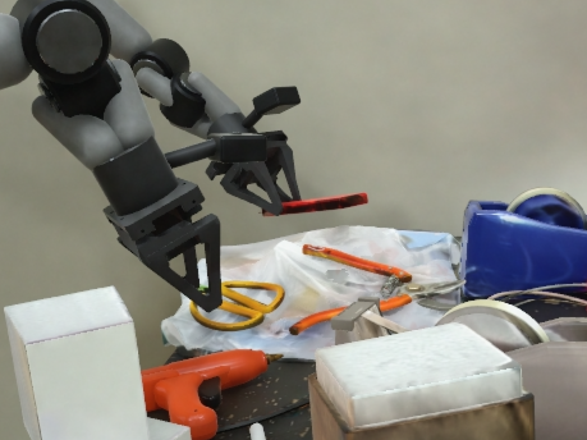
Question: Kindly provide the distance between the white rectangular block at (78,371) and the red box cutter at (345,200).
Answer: distance from the white rectangular block at (78,371) to the red box cutter at (345,200) is roughly 0.483 m

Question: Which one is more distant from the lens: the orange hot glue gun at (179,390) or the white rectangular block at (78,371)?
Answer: Given the orange hot glue gun at (179,390) and the white rectangular block at (78,371), the farther one from the lens is the orange hot glue gun.

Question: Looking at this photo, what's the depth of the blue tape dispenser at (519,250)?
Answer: The camera depth at the blue tape dispenser at (519,250) is 0.835 m.

